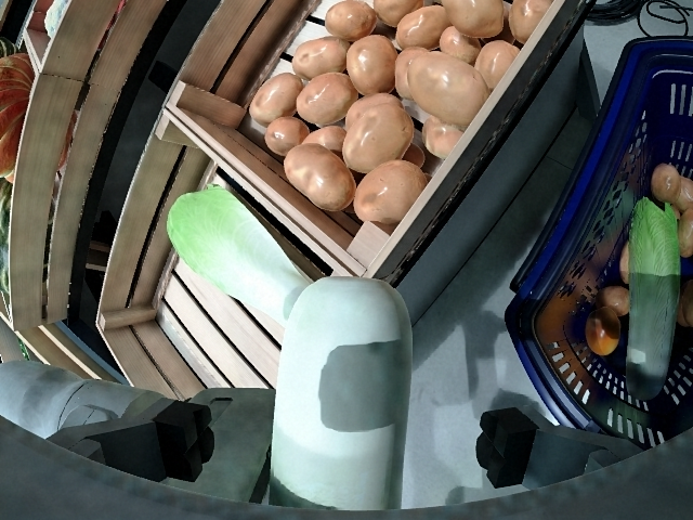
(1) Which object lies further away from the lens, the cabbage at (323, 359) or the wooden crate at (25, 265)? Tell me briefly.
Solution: It would be the wooden crate.
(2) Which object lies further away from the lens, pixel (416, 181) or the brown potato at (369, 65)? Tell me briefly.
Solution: It would be the brown potato at (369, 65).
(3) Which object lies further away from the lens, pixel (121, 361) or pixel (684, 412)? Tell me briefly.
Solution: It would be pixel (121, 361).
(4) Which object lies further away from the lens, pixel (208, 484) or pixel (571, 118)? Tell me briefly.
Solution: It would be pixel (571, 118).
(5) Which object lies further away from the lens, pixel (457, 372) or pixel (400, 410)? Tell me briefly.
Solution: It would be pixel (457, 372).
